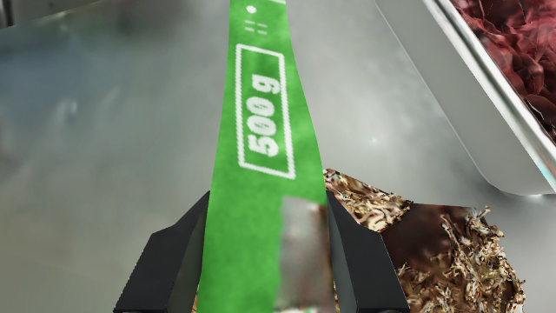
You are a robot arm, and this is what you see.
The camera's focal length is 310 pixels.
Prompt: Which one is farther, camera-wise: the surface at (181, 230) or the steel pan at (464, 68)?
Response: The steel pan at (464, 68).

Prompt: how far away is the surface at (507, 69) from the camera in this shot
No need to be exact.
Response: 21 cm.

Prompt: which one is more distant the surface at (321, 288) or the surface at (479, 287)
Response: The surface at (479, 287).

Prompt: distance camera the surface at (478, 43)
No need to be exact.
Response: 21 cm.

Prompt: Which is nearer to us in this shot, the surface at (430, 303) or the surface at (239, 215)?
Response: The surface at (239, 215).

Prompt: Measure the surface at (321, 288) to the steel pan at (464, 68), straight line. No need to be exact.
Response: 22 cm.

